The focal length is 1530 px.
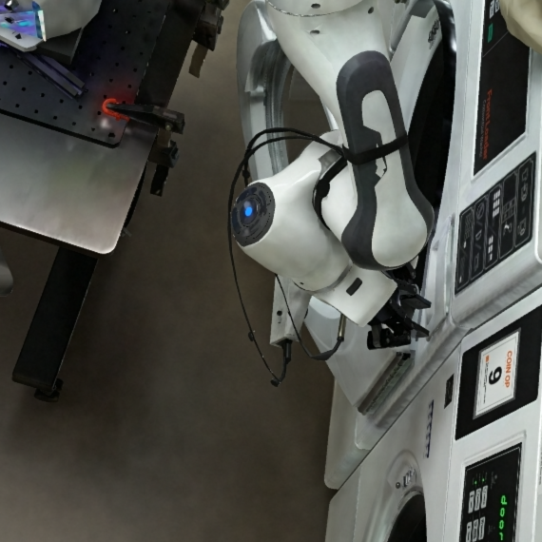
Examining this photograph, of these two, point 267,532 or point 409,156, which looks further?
point 267,532

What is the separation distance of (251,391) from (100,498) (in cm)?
32.7

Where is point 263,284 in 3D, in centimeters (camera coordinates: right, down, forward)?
(-1.3, 2.5, 277.6)

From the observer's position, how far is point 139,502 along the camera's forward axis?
2.59 m

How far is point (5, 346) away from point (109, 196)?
0.79 metres

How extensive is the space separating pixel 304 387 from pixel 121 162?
857 millimetres

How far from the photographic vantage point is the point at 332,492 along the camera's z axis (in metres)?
2.65

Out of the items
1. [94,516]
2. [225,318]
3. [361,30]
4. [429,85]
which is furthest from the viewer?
[225,318]

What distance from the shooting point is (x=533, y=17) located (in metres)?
1.65

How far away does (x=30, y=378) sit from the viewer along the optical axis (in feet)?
8.31

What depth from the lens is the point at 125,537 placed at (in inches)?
101.13

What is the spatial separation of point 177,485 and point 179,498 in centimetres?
2.3

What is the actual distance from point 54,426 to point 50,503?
13.4cm

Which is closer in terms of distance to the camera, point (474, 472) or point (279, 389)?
point (474, 472)

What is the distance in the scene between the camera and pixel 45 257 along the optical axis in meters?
2.73

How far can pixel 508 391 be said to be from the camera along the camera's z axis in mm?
1648

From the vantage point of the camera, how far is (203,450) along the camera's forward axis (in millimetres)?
2645

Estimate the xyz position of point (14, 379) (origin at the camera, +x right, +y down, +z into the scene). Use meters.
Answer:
(-0.426, 0.181, 2.546)

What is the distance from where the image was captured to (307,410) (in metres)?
2.70

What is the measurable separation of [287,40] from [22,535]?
4.326 feet

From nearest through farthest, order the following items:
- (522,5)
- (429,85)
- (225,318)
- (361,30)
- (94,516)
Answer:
1. (361,30)
2. (522,5)
3. (429,85)
4. (94,516)
5. (225,318)

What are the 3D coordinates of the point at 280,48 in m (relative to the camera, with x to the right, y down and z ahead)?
(0.013, -0.324, 2.238)

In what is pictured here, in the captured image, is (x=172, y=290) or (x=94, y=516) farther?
(x=172, y=290)
